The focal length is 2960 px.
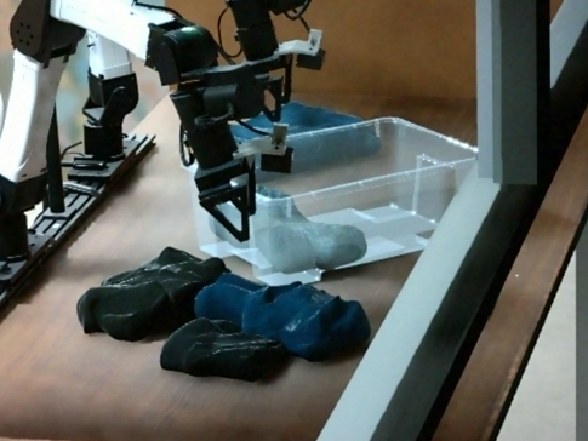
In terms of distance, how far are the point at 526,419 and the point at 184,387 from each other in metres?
1.94

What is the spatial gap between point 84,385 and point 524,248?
2.603ft

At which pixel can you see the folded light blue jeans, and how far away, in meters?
(346, 252), 4.226 meters

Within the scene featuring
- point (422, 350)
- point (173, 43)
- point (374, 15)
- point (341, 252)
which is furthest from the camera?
point (374, 15)

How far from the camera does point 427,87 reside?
16.831ft

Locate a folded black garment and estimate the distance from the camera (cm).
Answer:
[188, 274], 408.1 cm

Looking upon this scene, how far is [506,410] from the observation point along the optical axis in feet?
12.37

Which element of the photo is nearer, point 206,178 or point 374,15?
point 206,178

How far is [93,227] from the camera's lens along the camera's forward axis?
4.49 m

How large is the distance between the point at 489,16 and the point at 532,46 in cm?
6.2

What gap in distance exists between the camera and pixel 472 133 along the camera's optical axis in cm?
490.7

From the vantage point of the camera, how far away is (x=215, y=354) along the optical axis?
384.7 centimetres

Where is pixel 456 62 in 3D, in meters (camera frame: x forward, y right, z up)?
(5.104, 0.280, 0.273)

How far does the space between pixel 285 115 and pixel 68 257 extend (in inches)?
24.41

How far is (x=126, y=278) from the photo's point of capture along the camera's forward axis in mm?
4131

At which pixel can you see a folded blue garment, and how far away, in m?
(281,316), 3.946 m

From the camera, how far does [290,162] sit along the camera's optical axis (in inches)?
153.64

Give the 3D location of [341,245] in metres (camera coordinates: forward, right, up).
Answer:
(4.224, 0.067, -0.035)

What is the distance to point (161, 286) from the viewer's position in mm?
4016

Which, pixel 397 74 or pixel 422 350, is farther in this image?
pixel 397 74
